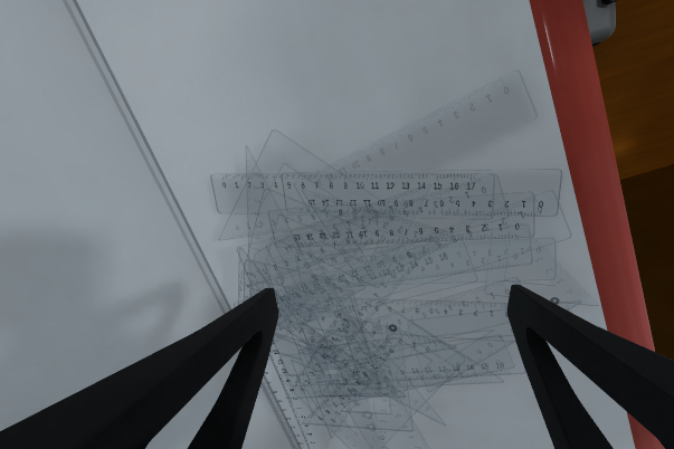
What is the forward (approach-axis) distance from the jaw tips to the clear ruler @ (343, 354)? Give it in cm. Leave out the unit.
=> 6.0
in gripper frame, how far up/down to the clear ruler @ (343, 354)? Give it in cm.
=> 10.6 down
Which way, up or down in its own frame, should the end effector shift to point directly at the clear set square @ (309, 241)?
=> down
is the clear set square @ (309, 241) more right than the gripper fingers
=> nope
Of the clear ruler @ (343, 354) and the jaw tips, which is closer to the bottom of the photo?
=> the clear ruler @ (343, 354)
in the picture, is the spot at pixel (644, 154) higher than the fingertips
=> yep
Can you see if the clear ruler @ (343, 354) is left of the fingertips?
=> yep
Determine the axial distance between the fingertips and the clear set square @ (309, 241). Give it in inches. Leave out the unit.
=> 2.9
